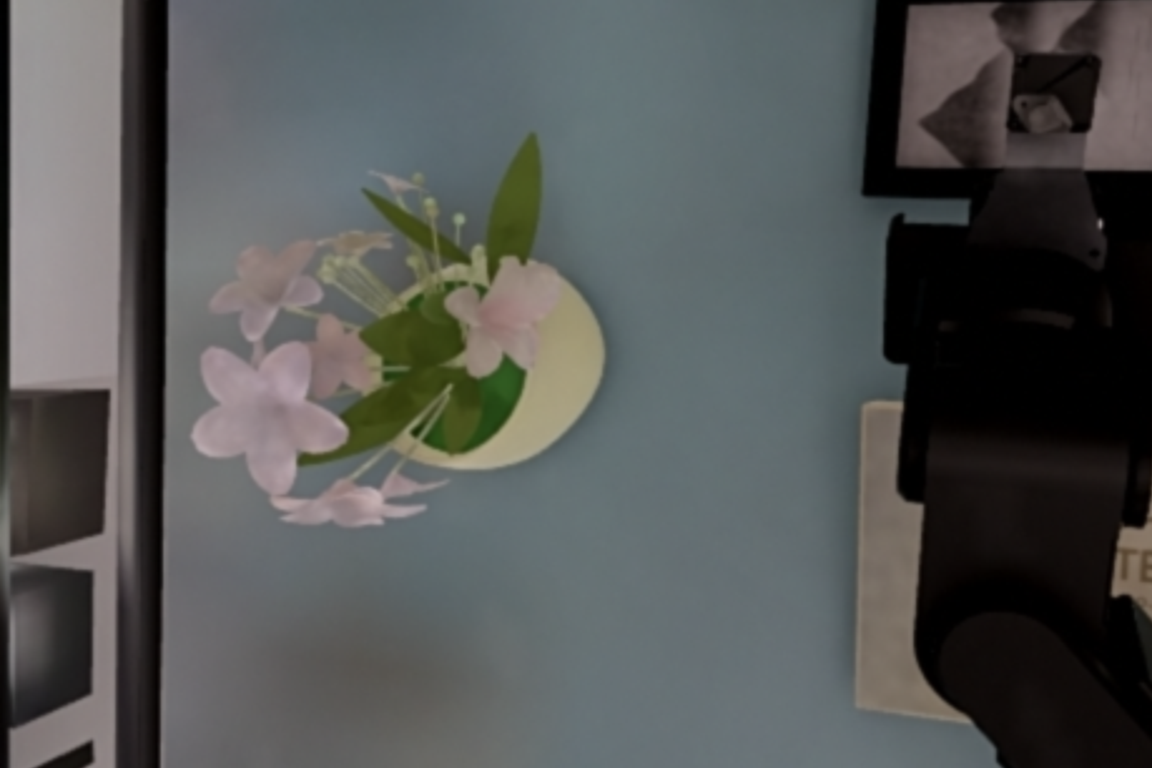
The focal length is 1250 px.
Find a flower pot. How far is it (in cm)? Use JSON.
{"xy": [425, 382], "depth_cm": 65.0}
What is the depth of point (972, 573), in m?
0.403
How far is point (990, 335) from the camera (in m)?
0.425
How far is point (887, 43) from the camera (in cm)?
62.8
